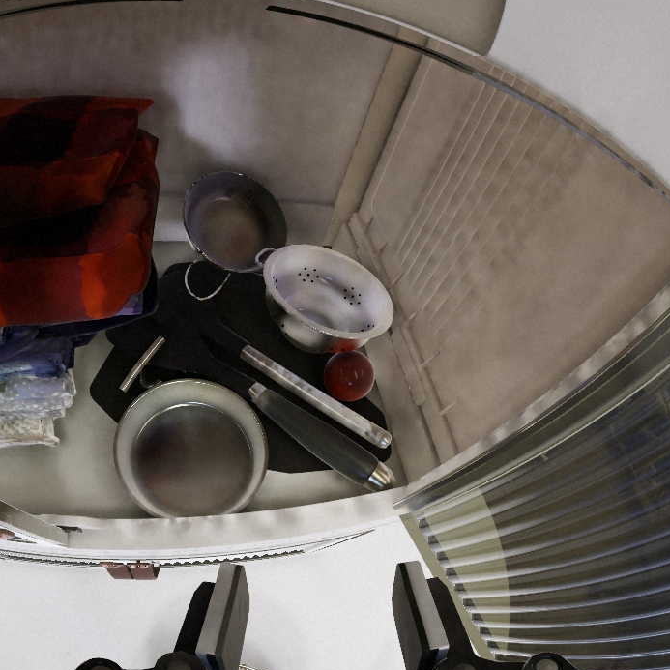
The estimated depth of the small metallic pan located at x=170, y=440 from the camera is 221 mm.
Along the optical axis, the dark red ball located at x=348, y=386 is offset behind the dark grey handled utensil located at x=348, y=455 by 39 mm.
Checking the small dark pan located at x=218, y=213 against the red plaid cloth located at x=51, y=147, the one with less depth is the red plaid cloth.
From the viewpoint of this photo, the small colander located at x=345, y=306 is 309 mm away.
